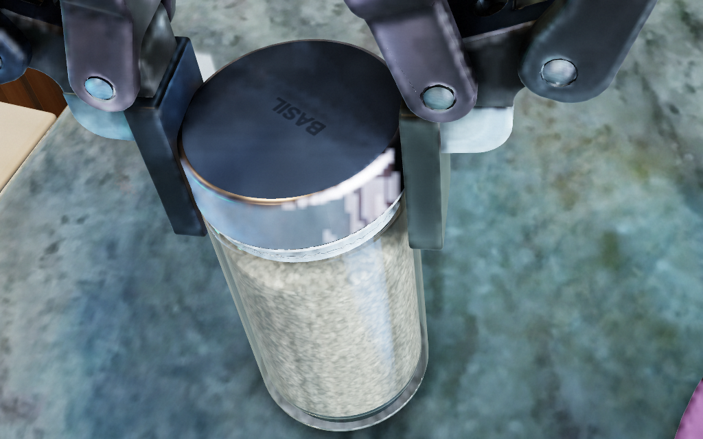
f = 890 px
### Is the point at (x=430, y=159) located more distant from the camera compared to the point at (x=82, y=145)?
[A] No
[B] Yes
A

### What is the distance between the camera and the point at (x=558, y=348)?
[A] 44.2 inches
[B] 26.4 inches
[C] 15.8 inches
[D] 9.5 inches
D

### Is the point at (x=231, y=88) nearer to the point the photo was taken from than the point at (x=36, y=342)?
[A] No
[B] Yes
B

### What is the true 3D distance from the point at (x=99, y=186) to the point at (x=36, y=342)?
[A] 4.1 inches
[B] 2.4 inches
[C] 6.9 inches
B

### Work out how far the point at (x=99, y=186) is from the camera's viewpoint.
[A] 17.8 inches
[B] 7.8 inches
[C] 11.8 inches
C

### Work out how far the point at (x=84, y=60) is from the camera's viewpoint.
[A] 5.8 inches
[B] 4.1 inches
A

### If I drew a straight line from the point at (x=82, y=145) to the point at (x=430, y=159), how long would it be?
[A] 7.6 inches
[B] 15.0 inches
[C] 3.8 inches
A

